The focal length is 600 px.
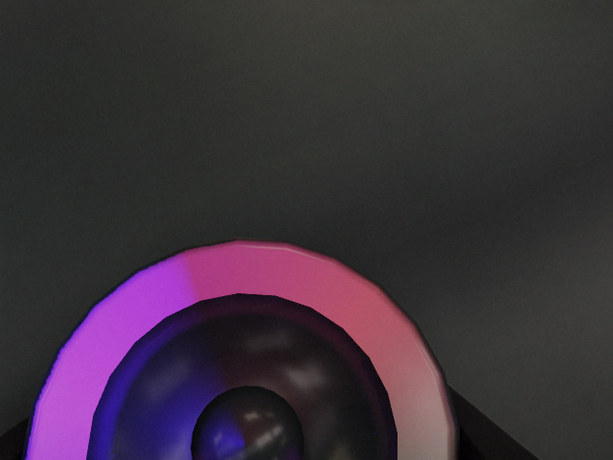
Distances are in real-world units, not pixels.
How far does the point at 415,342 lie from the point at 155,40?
13.5cm

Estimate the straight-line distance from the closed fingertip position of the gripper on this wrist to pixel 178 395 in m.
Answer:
0.026

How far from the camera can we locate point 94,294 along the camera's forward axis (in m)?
0.155

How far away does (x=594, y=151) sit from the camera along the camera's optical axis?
0.174 meters

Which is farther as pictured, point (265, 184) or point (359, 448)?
point (265, 184)

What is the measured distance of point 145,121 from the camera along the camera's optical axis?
171mm

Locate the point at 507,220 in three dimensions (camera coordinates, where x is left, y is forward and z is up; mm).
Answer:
(-55, 166, 3)

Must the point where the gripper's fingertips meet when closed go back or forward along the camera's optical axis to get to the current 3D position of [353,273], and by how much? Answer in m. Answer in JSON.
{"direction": "back", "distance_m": 0.023}

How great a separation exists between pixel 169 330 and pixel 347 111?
0.108m

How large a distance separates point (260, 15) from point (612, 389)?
14.4cm

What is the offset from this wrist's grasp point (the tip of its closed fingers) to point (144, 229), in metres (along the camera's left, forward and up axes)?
(0.034, 0.053, 0.032)

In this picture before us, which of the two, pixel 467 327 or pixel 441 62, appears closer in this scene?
pixel 467 327

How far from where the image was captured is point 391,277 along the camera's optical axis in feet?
0.524

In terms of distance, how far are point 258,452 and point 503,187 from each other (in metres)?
0.116

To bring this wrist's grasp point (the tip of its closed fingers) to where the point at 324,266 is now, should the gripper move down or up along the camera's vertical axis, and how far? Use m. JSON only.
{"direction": "up", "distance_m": 0.026}

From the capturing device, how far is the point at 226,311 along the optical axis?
0.085 metres

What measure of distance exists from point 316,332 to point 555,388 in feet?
0.312

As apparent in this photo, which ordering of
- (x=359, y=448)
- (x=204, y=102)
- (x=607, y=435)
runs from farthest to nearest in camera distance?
(x=204, y=102) > (x=607, y=435) > (x=359, y=448)

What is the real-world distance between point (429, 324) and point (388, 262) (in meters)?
0.019

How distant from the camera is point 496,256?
163mm

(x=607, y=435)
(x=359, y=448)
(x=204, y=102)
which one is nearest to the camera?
(x=359, y=448)

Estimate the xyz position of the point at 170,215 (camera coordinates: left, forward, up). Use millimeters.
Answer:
(37, 163, 4)

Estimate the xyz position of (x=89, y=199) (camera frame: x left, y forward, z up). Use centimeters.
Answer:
(5.9, 16.3, 0.8)

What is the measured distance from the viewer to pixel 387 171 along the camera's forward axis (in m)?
0.169

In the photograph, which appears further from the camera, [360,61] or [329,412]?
[360,61]

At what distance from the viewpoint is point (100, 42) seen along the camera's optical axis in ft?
0.586

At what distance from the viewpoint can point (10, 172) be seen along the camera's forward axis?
165 millimetres
